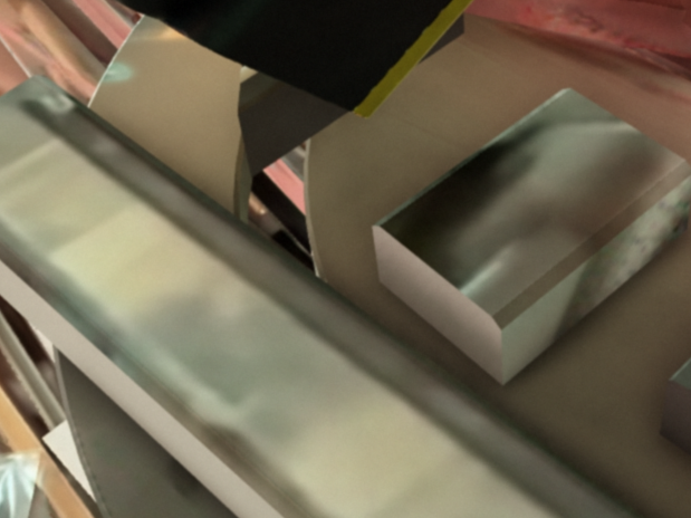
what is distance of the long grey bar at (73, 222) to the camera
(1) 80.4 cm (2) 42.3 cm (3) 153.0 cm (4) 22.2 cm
4

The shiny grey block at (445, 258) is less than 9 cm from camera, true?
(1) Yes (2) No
2

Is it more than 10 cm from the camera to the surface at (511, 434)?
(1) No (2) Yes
2

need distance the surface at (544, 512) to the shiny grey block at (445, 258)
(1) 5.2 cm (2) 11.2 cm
1

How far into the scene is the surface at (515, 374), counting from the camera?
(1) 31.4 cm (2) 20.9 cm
2

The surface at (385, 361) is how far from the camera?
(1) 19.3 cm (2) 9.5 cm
1

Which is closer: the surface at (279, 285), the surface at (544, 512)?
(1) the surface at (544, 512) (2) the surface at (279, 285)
1

